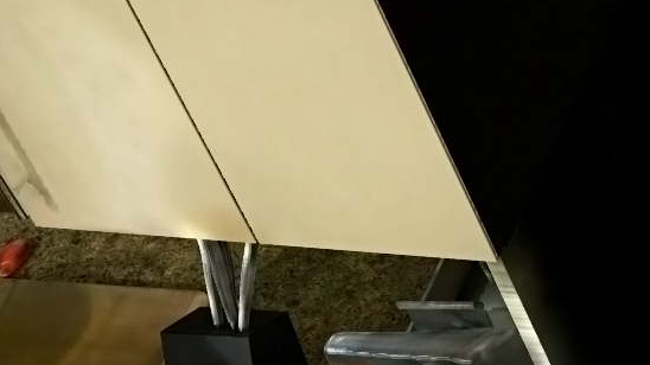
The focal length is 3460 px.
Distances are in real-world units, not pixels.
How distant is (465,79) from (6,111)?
21.13 inches

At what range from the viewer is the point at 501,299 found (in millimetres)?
4353

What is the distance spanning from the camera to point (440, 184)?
11.560ft

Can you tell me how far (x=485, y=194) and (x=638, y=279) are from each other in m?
0.396

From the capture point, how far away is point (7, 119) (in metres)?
3.740

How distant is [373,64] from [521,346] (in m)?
0.791

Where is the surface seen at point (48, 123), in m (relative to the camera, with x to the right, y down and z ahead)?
(-0.296, -0.063, 3.717)

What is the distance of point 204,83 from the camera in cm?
355.0

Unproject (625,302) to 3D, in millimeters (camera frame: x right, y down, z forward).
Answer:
(336, 135, 3861)

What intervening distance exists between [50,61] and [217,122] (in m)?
0.190

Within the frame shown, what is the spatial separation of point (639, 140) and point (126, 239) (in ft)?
3.429

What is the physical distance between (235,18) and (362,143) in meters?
0.194

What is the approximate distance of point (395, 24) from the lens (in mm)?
3371

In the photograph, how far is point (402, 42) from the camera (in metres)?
3.385

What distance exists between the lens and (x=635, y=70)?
3849 mm

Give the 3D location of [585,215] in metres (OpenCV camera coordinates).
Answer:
(0.283, 0.036, 3.760)

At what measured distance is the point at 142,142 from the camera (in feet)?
12.057

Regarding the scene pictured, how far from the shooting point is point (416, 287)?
174.86 inches
